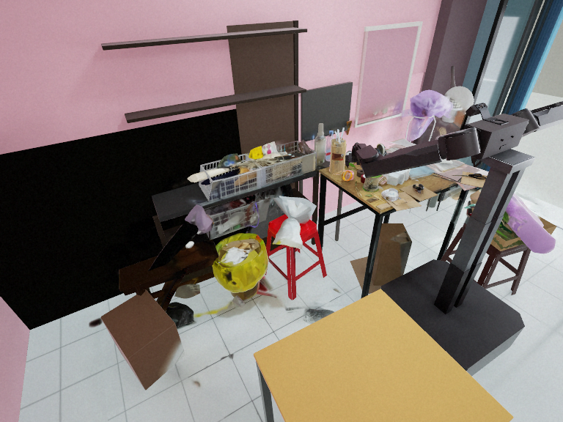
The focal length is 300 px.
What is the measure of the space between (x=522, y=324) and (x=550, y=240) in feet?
1.615

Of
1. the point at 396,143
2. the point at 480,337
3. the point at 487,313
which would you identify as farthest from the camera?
the point at 396,143

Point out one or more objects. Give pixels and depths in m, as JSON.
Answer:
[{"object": "purple wrapping", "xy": [534, 226], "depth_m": 1.732}, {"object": "small stool", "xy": [526, 253], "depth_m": 1.936}, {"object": "basket", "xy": [297, 164], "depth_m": 2.136}, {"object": "red plastic stool", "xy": [308, 231], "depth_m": 2.037}]

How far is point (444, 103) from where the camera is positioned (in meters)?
2.332

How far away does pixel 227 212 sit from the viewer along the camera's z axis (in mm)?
2034

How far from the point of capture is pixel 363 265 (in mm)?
2420

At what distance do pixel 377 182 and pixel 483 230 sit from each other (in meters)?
0.604

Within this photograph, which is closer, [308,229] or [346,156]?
[346,156]

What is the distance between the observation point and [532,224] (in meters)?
1.740

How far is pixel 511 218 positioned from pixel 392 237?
27.14 inches

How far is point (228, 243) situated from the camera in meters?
2.108

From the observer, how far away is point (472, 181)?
1855mm

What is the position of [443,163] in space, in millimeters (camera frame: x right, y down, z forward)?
(1098, -325, 2034)

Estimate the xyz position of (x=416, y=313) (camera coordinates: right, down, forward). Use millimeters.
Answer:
(789, 601, 1755)

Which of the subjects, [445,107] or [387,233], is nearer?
[387,233]

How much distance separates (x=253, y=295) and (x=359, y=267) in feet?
2.854

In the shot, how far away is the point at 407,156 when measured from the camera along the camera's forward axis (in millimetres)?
1293

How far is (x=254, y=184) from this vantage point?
2032 mm
